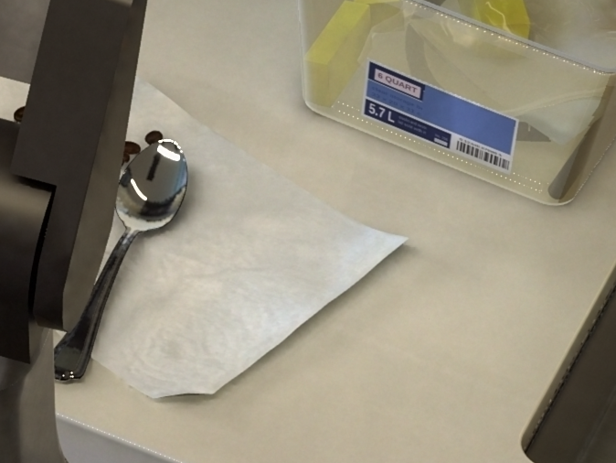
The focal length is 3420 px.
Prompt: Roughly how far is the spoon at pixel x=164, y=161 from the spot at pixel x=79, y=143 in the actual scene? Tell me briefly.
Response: Approximately 2.2ft.

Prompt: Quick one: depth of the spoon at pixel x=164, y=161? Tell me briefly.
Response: About 5.8ft.

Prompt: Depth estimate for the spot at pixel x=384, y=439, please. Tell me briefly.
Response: About 5.4ft from the camera.

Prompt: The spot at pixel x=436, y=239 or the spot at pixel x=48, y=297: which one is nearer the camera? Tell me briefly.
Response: Should be the spot at pixel x=48, y=297.

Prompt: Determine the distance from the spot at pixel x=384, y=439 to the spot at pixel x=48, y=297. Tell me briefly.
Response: approx 1.9ft

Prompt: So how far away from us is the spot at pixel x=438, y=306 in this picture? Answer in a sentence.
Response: The camera is 5.7ft from the spot at pixel x=438, y=306.

